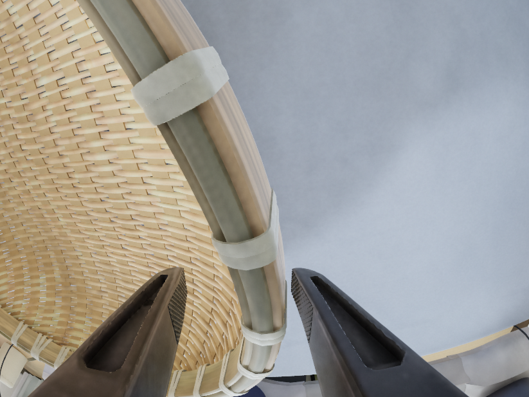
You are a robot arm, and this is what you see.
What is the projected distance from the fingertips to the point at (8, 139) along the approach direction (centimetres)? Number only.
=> 6.8
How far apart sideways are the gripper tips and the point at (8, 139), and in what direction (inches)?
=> 5.7 left
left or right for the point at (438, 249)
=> right
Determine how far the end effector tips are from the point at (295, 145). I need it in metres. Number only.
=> 0.085
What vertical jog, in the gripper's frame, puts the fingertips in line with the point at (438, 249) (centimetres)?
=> 3.3 down
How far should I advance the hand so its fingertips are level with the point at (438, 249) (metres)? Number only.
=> 0.073
